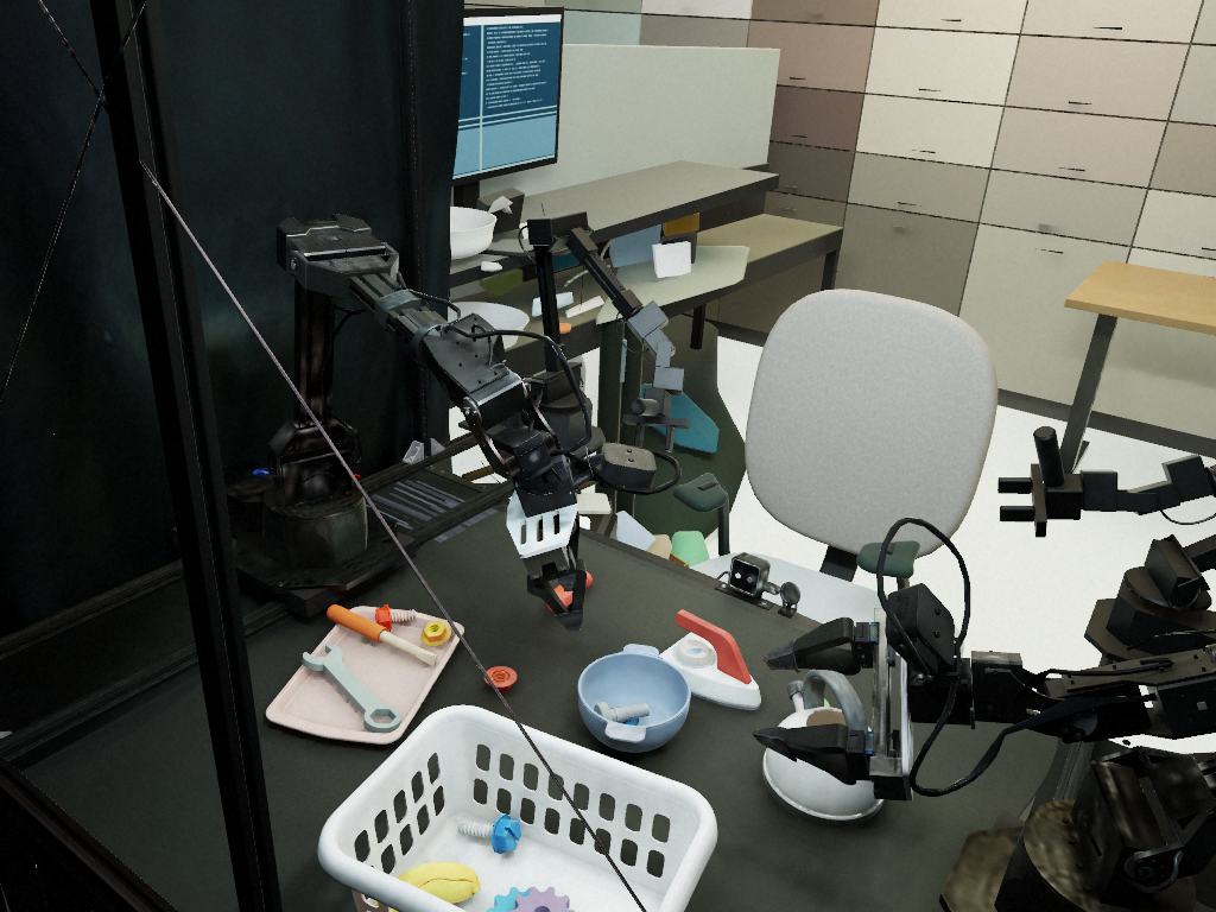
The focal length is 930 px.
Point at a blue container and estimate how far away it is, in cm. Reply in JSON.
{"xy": [667, 683], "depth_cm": 102.2}
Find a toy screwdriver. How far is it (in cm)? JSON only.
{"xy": [341, 615], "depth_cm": 110.7}
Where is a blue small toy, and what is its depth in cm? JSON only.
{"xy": [502, 836], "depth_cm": 81.9}
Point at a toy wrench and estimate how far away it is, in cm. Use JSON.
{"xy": [344, 683], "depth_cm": 101.3}
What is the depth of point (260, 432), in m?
1.342
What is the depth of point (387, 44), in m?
1.300
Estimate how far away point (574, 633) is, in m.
1.149
